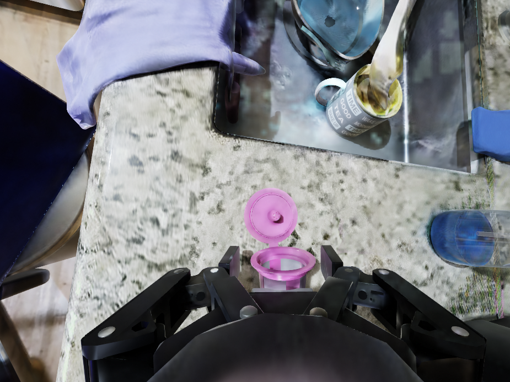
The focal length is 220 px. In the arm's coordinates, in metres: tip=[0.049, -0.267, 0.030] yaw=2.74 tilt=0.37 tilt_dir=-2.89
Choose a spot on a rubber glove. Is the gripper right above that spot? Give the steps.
Rubber glove: at (197, 10)
Where the gripper would land: (274, 250)
Offset right in the picture ≈ -0.073 m
Offset up in the picture ≈ 0.213 m
Picture right, in the arm's axes = (cos(yaw), sin(yaw)) = (cos(2.74), sin(2.74)) = (-0.920, 0.391)
Picture up, in the arm's axes = (-sin(yaw), cos(yaw)) = (-0.391, -0.920)
Move = offset right * picture right + offset up * picture up = -0.073 * (-0.920, 0.391) + 0.213 * (-0.391, -0.920) = (-0.016, -0.225) m
Target = tip + move = (0.049, -0.267) + (-0.016, -0.225) = (0.033, -0.492) m
Length of the move = sqrt((-0.016)^2 + (-0.225)^2) = 0.226 m
Lined up (within 0.02 m)? 0.226 >= 0.02, so no
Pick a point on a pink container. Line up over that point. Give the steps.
Pink container: at (279, 216)
Where the gripper would land: (274, 250)
Offset right in the picture ≈ 0.001 m
Offset up in the picture ≈ 0.031 m
Picture right, in the arm's axes = (cos(yaw), sin(yaw)) = (cos(2.74), sin(2.74)) = (-0.920, 0.391)
Picture up, in the arm's axes = (-sin(yaw), cos(yaw)) = (-0.391, -0.920)
Move = offset right * picture right + offset up * picture up = 0.001 * (-0.920, 0.391) + 0.031 * (-0.391, -0.920) = (-0.013, -0.028) m
Target = tip + move = (0.049, -0.267) + (-0.013, -0.028) = (0.036, -0.295) m
Length of the move = sqrt((-0.013)^2 + (-0.028)^2) = 0.031 m
Lined up already (within 0.02 m)? 0.031 >= 0.02, so no
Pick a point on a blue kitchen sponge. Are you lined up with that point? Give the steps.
Blue kitchen sponge: at (489, 139)
Where the gripper would land: (274, 250)
Offset right in the picture ≈ 0.294 m
Offset up in the picture ≈ 0.134 m
Picture right, in the arm's axes = (cos(yaw), sin(yaw)) = (cos(2.74), sin(2.74)) = (-0.920, 0.391)
Picture up, in the arm's axes = (-sin(yaw), cos(yaw)) = (-0.391, -0.920)
Move = offset right * picture right + offset up * picture up = 0.294 * (-0.920, 0.391) + 0.134 * (-0.391, -0.920) = (-0.323, -0.008) m
Target = tip + move = (0.049, -0.267) + (-0.323, -0.008) = (-0.274, -0.275) m
Length of the move = sqrt((-0.323)^2 + (-0.008)^2) = 0.323 m
Lined up (within 0.02 m)? 0.323 >= 0.02, so no
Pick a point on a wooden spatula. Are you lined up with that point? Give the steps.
Wooden spatula: at (390, 60)
Where the gripper would land: (274, 250)
Offset right in the picture ≈ 0.173 m
Offset up in the picture ≈ 0.246 m
Picture right, in the arm's axes = (cos(yaw), sin(yaw)) = (cos(2.74), sin(2.74)) = (-0.920, 0.391)
Picture up, in the arm's axes = (-sin(yaw), cos(yaw)) = (-0.391, -0.920)
Move = offset right * picture right + offset up * picture up = 0.173 * (-0.920, 0.391) + 0.246 * (-0.391, -0.920) = (-0.255, -0.159) m
Target = tip + move = (0.049, -0.267) + (-0.255, -0.159) = (-0.206, -0.426) m
Length of the move = sqrt((-0.255)^2 + (-0.159)^2) = 0.301 m
Lined up (within 0.02 m)? 0.301 >= 0.02, so no
